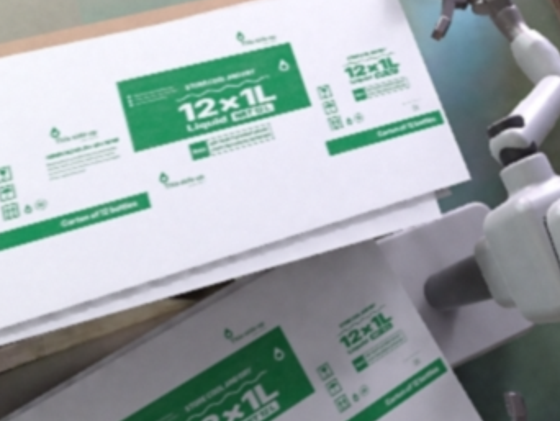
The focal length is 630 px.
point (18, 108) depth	1.42 m.
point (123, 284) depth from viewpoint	1.34 m.
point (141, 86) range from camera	1.44 m.
